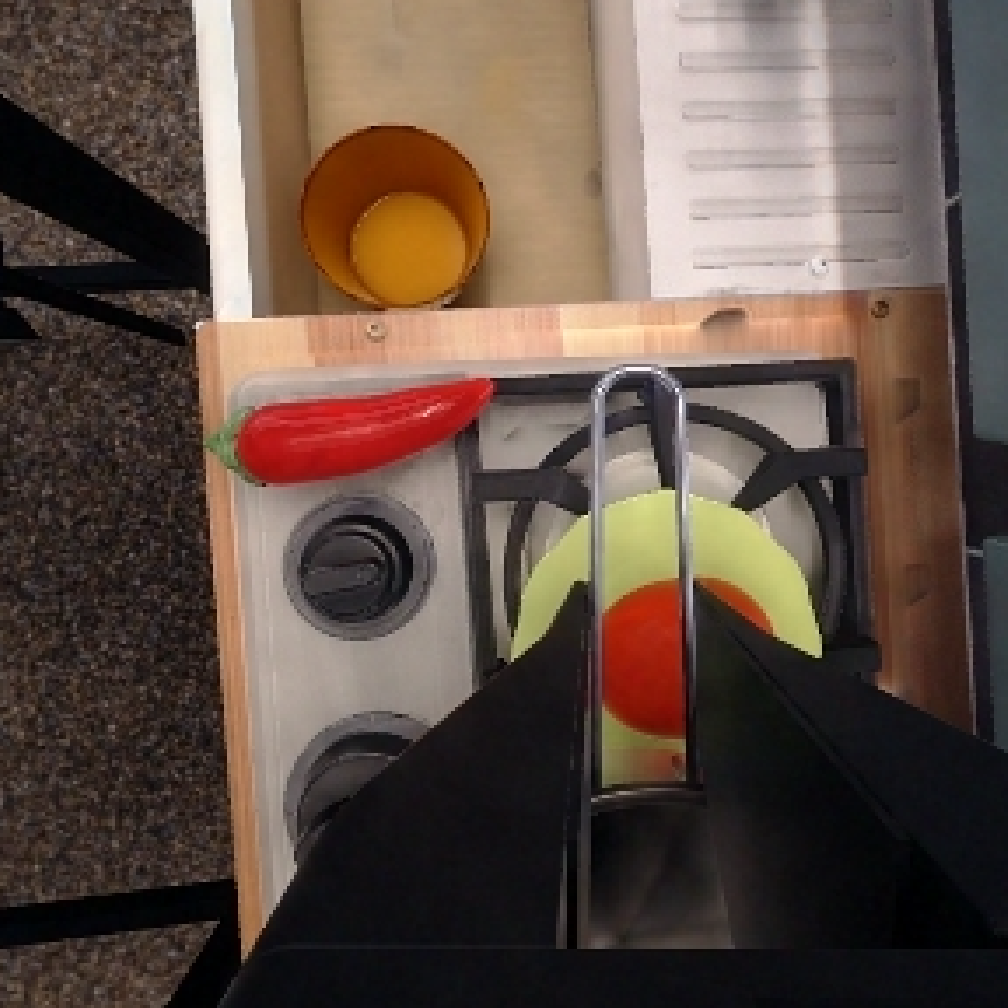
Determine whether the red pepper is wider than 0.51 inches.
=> Yes.
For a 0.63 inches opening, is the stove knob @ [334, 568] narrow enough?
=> No.
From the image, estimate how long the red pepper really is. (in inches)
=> 3.0
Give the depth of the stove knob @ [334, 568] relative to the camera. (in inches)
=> 7.2
